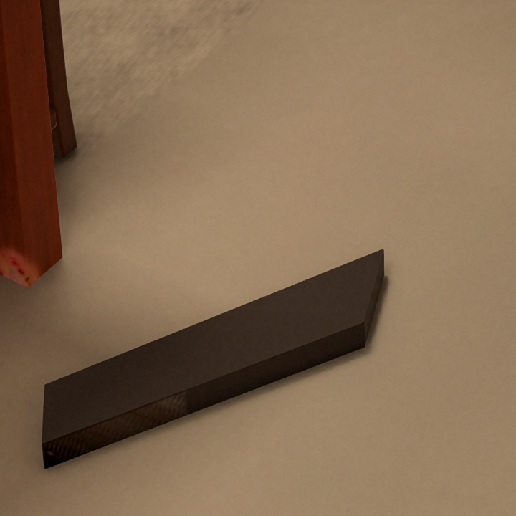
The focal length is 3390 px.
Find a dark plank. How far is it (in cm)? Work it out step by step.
Pixel: (322, 324)
Opposite edges: (42, 431), (378, 296)
Size in pixels = sqrt((378 - 42)**2 + (431 - 296)**2) = 362 px
Real size ~ 44.5 cm
Depth = focal length * real size / size in pixels = 3390 * 44.5 / 362 = 416.7 cm
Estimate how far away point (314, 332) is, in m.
3.972
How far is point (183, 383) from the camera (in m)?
3.920
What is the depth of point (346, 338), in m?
3.982
